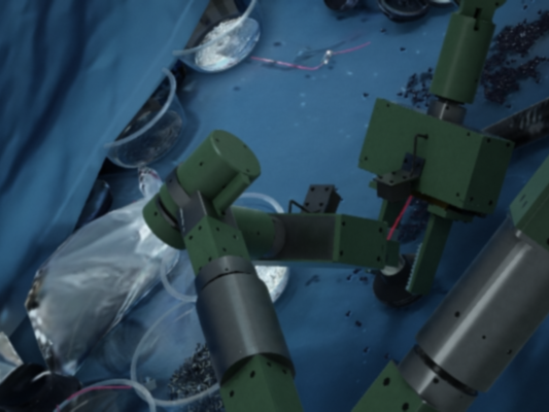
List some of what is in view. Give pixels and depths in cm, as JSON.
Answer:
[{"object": "scattered black screws", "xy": [511, 71], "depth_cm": 233.4}]

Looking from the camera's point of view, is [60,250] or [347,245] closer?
[347,245]

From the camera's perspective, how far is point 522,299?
1621mm

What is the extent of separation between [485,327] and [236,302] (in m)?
0.231

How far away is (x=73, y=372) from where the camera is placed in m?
2.341

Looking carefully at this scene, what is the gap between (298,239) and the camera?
2.002 m

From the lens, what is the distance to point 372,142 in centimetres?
220.0

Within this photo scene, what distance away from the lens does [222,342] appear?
1.753m

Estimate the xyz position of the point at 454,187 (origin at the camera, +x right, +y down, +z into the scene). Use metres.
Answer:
(0.166, -0.017, 2.107)

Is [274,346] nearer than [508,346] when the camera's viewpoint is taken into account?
No

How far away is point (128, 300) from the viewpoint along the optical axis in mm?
2345

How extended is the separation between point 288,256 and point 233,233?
154 millimetres

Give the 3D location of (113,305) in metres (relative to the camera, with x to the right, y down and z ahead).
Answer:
(-0.164, 0.102, 2.342)

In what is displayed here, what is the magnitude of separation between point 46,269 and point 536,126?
53.2 centimetres

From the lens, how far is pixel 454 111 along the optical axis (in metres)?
2.142

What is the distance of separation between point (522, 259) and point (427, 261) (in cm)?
53.0

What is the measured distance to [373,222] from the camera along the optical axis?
2.013 metres

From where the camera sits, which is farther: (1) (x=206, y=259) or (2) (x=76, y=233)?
(2) (x=76, y=233)
